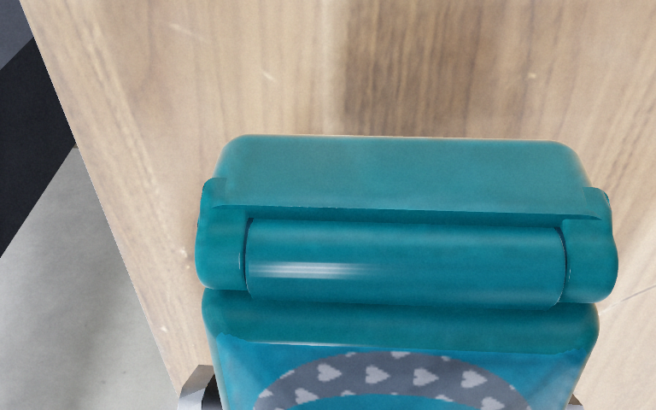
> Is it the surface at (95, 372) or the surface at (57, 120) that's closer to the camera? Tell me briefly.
The surface at (57, 120) is closest.
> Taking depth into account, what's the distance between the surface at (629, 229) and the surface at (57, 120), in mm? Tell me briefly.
About 605 mm, straight-line.
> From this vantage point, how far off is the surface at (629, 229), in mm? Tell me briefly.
I'd say 253 mm.
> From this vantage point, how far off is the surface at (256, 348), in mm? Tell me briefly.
I'd say 64 mm.
